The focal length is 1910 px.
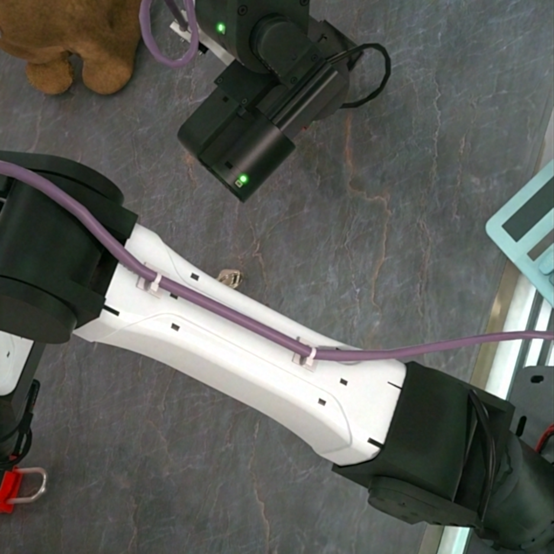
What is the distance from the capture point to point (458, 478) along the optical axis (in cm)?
116.1

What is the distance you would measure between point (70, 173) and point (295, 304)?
16.99 inches

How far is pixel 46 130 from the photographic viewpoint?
179.3cm

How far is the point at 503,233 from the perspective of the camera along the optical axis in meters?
1.347

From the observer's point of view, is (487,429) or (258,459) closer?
(487,429)

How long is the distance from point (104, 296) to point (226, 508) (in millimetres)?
381

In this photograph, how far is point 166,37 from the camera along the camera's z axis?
1750 mm

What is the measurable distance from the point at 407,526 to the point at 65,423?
1.239 feet

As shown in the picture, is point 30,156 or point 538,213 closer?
point 30,156

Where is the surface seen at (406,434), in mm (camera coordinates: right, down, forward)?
(77, 94, 1138)

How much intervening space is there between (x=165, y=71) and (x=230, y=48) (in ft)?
1.323

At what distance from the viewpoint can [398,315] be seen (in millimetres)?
1402

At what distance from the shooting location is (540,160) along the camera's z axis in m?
1.400

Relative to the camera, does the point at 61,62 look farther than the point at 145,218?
Yes

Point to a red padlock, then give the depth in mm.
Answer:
[11,483], 1557 mm

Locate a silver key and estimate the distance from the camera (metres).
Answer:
(223, 275), 1.537 metres

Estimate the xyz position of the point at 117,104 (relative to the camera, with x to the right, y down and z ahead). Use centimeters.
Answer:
(-14.6, -15.8, 174.6)

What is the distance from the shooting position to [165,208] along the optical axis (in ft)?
5.343

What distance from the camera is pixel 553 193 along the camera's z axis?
4.390 feet
